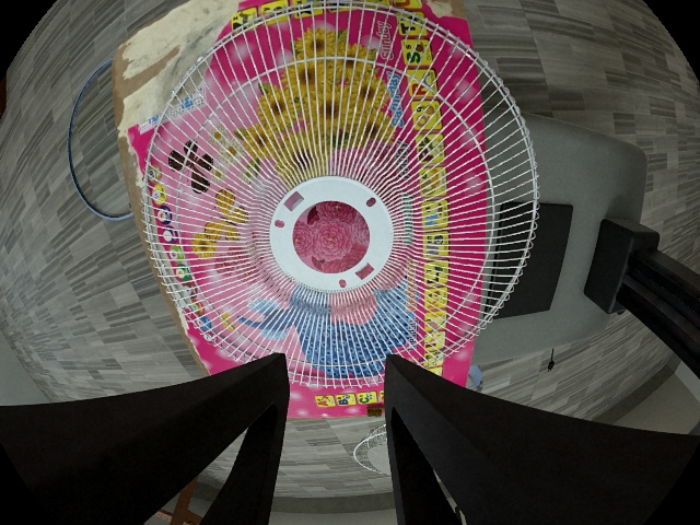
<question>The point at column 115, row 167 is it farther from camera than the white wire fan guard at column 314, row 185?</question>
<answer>Yes</answer>
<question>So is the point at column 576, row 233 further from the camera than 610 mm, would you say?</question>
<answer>No</answer>
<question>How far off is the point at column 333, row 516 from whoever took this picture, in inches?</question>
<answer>43.7 in</answer>
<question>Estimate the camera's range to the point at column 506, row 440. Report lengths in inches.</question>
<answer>0.7 in</answer>
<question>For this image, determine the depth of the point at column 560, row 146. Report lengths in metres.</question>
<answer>0.294 m</answer>
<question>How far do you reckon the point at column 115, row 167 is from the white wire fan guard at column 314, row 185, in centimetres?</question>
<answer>68.3 cm</answer>
